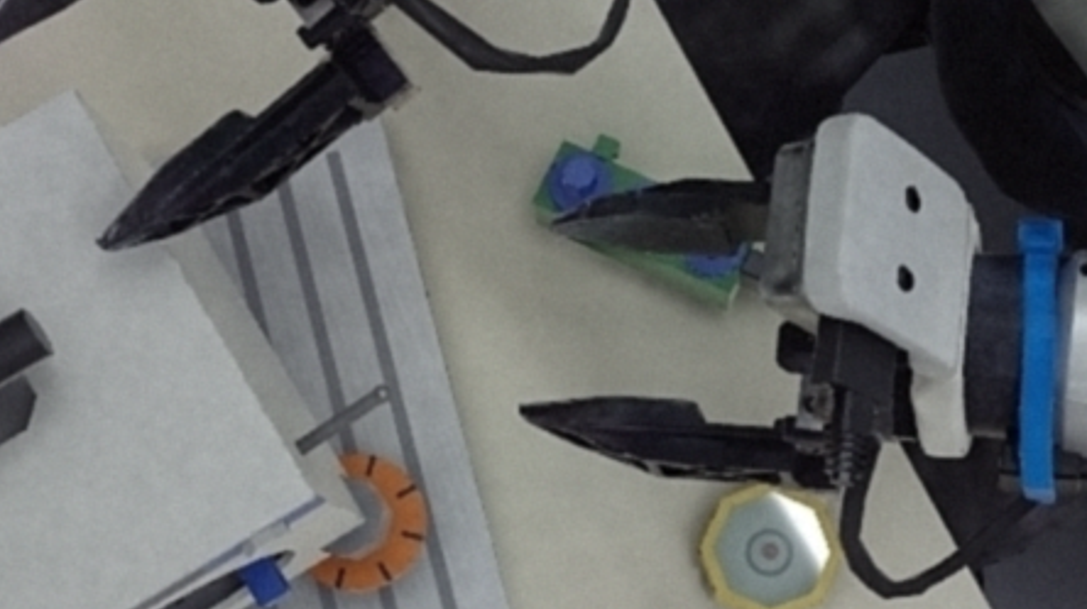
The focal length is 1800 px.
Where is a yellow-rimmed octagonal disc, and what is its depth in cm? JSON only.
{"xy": [767, 561], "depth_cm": 62.6}
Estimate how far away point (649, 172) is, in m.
0.672
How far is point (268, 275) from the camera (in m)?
0.648
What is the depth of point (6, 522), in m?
0.474
